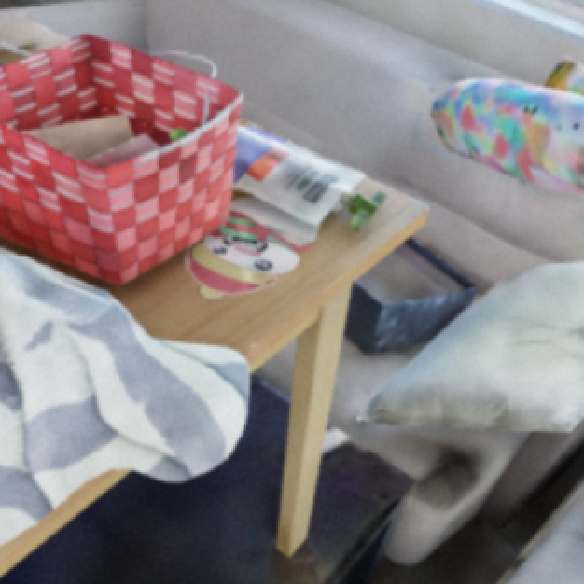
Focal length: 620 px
Question: Is the gap between the camera and the white pillow at pixel (x=538, y=383) smaller than 1.9 m? (Y/N)
Answer: Y

Question: Depth reading at the red checkered container at pixel (x=112, y=202)? [meters]
Answer: 0.346 m

Question: camera to the snack packet at pixel (x=282, y=166) distance pls
[meters]
Answer: 0.505 m

Question: Guess how far the spot at (x=319, y=146) is from the lens. [meters]
Answer: 1.887 m

Question: What's the depth of the spot at (x=150, y=521) in this frame? [meters]
Answer: 0.838 m

Question: How far is the spot at (x=489, y=439) from me, looking through this camera? [meters]
Answer: 1.134 m

Question: Any idea how far the snack packet at pixel (x=282, y=166) is from the spot at (x=527, y=321)? [meters]
Answer: 0.747 m

Question: What distance is the spot at (x=489, y=111) from the camera at? [meters]
Answer: 1.312 m

